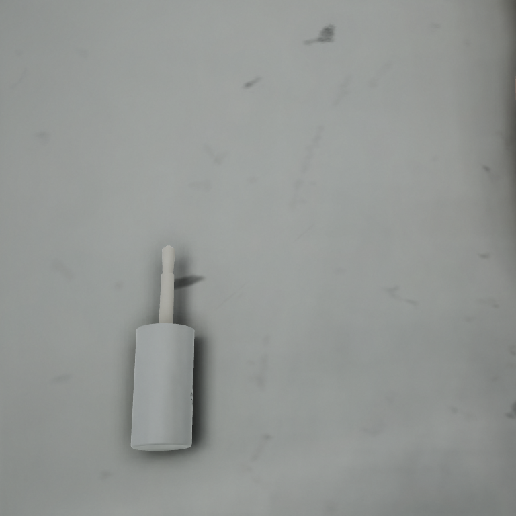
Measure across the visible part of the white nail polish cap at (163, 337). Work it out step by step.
Physical span ≈ 5.7 cm
Opposite edges: (161, 450), (166, 245)
Apparent span = sqrt((166 - 161)^2 + (450 - 245)^2) = 205 px
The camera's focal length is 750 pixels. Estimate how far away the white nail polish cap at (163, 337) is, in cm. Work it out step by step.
Depth = focal length * physical span / apparent span = 750 * 5.7 / 205 = 20.9 cm
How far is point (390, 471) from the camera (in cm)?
19.8
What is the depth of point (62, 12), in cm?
25.8
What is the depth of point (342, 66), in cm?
24.2
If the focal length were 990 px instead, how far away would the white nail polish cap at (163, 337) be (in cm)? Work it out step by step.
Depth = focal length * physical span / apparent span = 990 * 5.7 / 205 = 27.5 cm
